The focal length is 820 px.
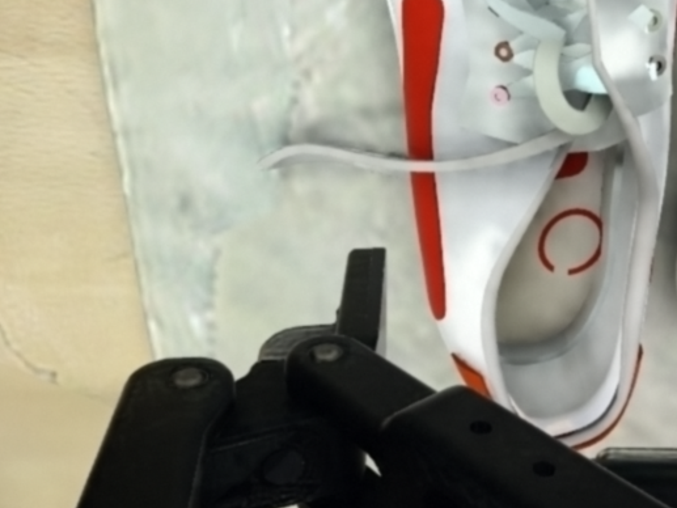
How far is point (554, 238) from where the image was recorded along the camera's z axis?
0.902 feet

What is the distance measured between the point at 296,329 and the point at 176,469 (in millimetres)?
43

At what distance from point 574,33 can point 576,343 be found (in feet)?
0.402

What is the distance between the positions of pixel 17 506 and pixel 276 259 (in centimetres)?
17.2

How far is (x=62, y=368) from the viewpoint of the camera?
13.17 inches

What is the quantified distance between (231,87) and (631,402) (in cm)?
19.4

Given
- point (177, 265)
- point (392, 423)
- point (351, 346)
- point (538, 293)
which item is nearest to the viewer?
point (392, 423)

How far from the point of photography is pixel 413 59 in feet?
0.749

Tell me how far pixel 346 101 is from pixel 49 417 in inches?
7.22

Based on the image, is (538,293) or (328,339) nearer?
(328,339)

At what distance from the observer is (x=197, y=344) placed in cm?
32.3

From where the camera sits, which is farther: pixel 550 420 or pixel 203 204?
pixel 203 204

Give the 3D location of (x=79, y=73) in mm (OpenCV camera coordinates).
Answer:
(-87, -61, 281)

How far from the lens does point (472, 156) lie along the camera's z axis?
215mm

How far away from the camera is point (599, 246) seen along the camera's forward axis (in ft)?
0.902

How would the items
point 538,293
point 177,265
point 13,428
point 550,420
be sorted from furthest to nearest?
1. point 13,428
2. point 177,265
3. point 538,293
4. point 550,420

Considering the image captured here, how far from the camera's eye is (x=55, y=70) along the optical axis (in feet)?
0.922

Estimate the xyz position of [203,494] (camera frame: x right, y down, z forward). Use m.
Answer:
(-0.018, 0.032, 0.111)

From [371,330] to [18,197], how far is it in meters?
0.217

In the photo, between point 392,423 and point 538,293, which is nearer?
point 392,423

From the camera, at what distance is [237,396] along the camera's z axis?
0.116m

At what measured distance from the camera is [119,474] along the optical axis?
9.2 centimetres

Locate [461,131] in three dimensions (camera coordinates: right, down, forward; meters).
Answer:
(0.033, -0.033, 0.222)
